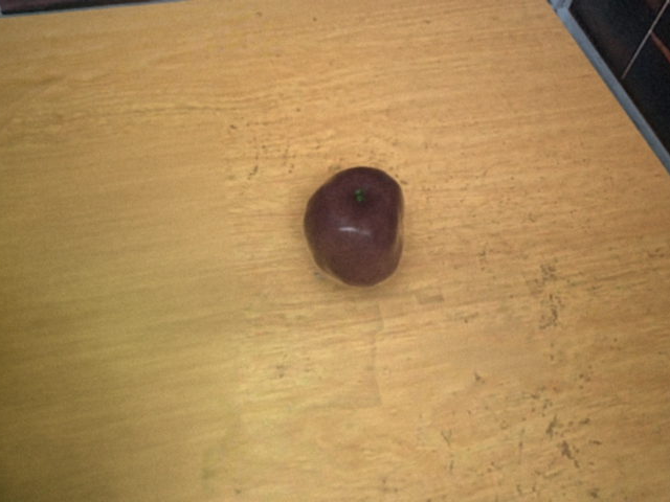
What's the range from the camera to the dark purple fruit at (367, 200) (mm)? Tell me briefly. It's 262 millimeters away.
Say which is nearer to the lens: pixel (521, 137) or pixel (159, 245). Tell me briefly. Should be pixel (159, 245).
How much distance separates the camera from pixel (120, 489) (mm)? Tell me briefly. I'd estimate 239 millimeters.
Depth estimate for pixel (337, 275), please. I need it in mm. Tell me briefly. Around 270 millimeters.
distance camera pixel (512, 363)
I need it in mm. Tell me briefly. It's 276 millimeters away.
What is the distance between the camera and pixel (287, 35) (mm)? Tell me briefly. It's about 412 millimeters away.
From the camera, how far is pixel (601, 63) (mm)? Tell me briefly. It's roughly 478 millimeters from the lens.
